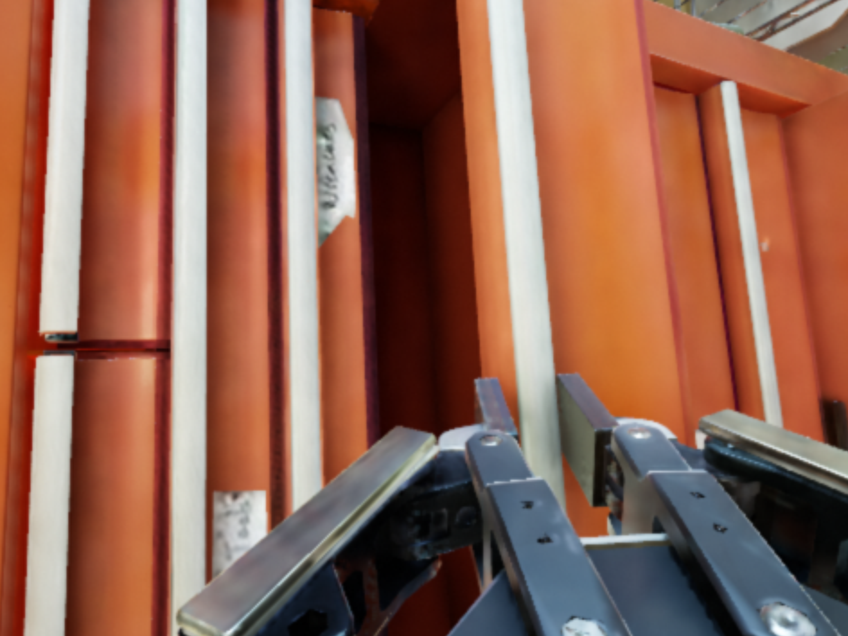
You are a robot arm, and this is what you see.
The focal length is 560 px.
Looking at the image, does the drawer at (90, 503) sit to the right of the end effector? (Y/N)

N

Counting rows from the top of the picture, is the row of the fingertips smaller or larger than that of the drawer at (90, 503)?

Smaller

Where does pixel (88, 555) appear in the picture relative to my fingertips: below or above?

Below

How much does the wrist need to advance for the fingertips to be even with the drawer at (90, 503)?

Approx. 0.033 m

